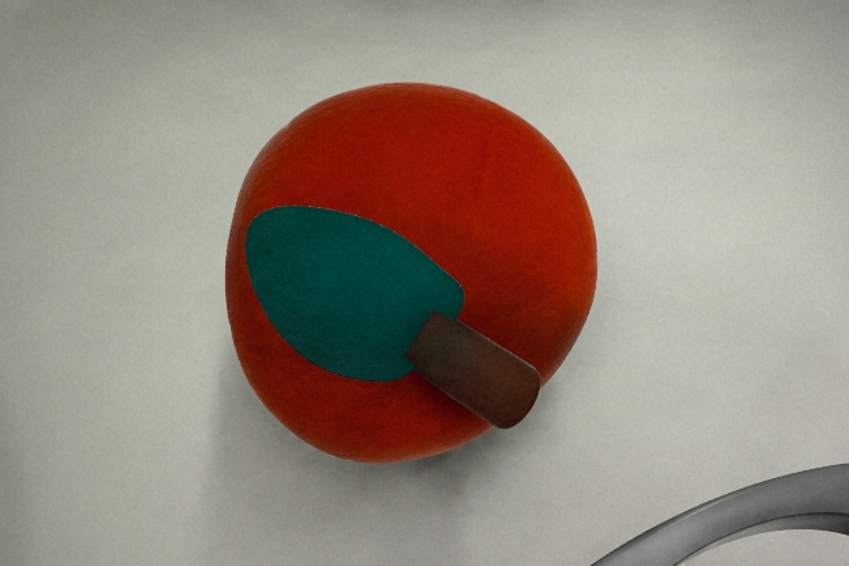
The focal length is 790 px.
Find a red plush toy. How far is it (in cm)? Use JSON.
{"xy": [353, 296], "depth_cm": 12.9}
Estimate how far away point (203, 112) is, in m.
0.269
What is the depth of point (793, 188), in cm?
22.9
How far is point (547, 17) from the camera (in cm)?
28.5
